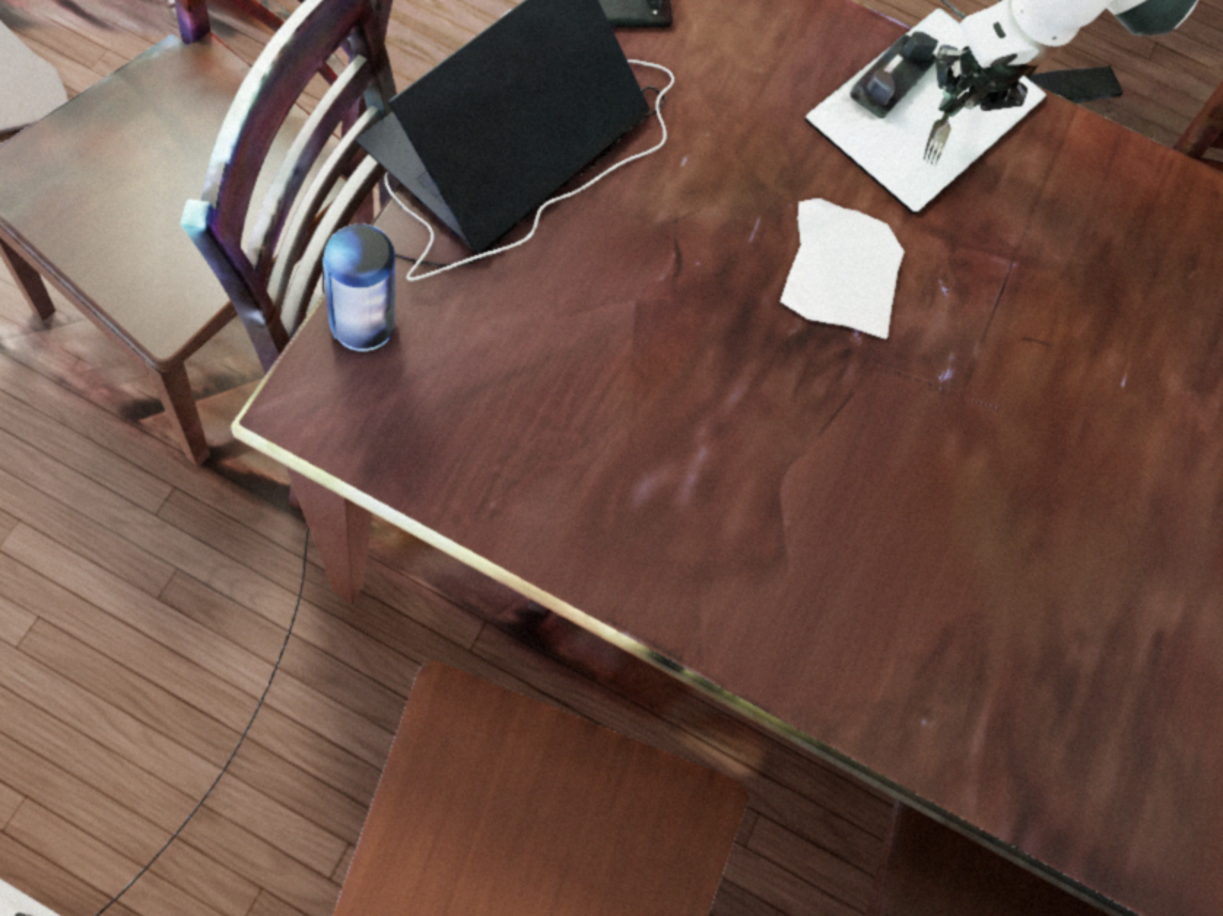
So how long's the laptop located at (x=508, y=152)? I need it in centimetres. 34
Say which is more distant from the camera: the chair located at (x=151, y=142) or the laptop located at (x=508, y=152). chair
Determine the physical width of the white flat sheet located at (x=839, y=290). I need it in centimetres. 13
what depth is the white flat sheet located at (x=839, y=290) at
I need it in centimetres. 176
